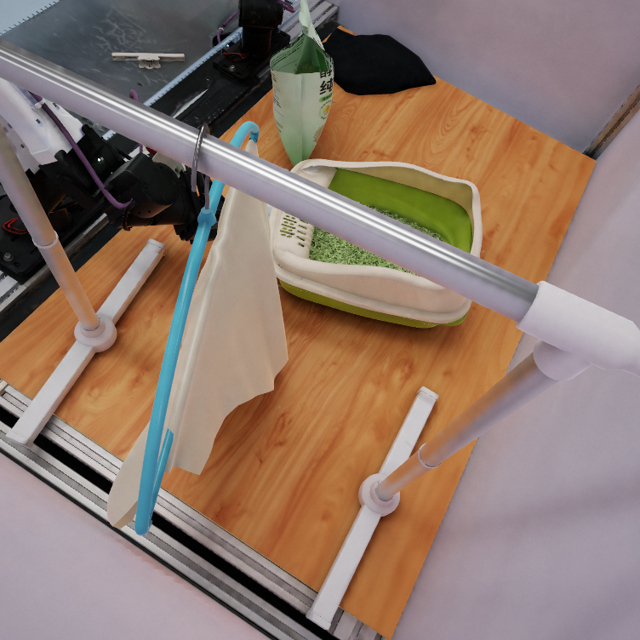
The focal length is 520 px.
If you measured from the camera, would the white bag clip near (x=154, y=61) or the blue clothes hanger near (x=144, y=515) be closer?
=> blue clothes hanger
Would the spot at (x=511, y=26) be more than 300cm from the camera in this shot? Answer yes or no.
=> No
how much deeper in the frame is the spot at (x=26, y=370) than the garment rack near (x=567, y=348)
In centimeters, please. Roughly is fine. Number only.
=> 49
